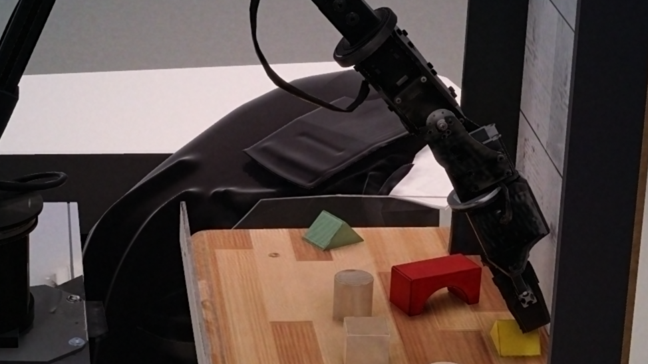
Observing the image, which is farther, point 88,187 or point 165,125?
point 165,125

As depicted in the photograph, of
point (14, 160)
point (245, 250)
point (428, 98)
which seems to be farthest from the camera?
point (14, 160)

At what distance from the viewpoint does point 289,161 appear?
1867 mm

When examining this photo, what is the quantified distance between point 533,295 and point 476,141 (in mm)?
113

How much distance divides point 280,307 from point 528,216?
0.208 meters

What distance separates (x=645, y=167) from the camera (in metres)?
1.298

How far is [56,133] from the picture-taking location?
203.2cm

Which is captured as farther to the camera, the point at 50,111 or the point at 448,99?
the point at 50,111

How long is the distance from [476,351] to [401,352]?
5.3 cm

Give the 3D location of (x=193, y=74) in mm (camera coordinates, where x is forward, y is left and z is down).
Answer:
(2209, 133, -110)

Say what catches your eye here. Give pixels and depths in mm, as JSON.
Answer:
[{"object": "green triangular block", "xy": [341, 234], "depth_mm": 1678}, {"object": "wooden cube", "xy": [368, 353], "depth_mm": 1473}, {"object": "cylinder", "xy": [348, 289], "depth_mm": 1544}, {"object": "red arch block", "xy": [408, 284], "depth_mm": 1559}]

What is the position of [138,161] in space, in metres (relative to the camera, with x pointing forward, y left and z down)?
(1.982, 0.170, -0.019)

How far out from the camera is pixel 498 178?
145.6 cm

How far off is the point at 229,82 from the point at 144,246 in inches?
16.84

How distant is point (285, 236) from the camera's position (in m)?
1.699

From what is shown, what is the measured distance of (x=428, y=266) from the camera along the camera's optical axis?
157.9cm

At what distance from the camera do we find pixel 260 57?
55.34 inches

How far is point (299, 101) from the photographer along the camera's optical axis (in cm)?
205.9
